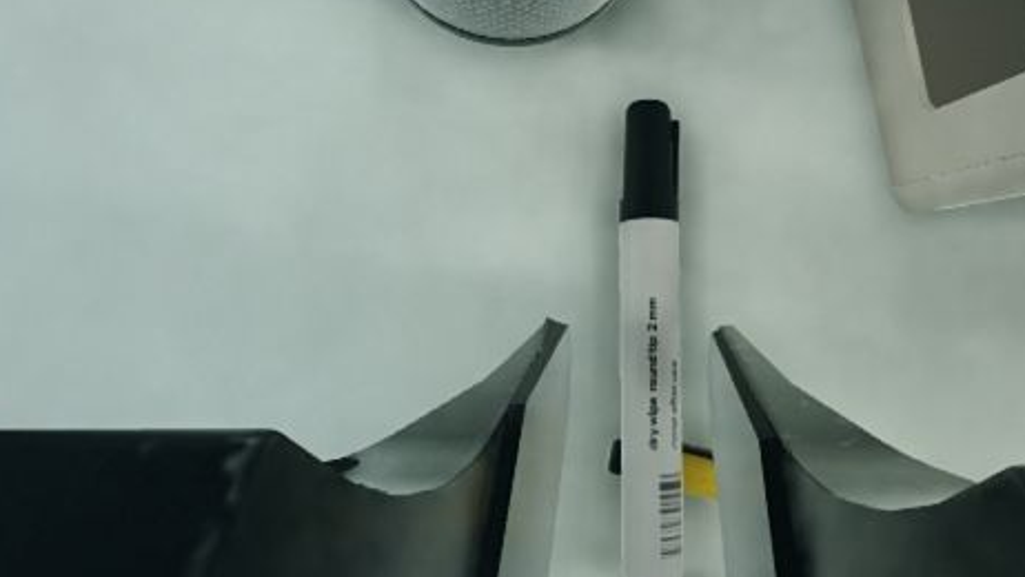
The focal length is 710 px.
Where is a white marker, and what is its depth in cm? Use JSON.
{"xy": [646, 333], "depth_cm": 17.8}
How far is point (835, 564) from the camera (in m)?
0.066
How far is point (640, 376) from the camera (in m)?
0.177
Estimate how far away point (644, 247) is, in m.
0.182
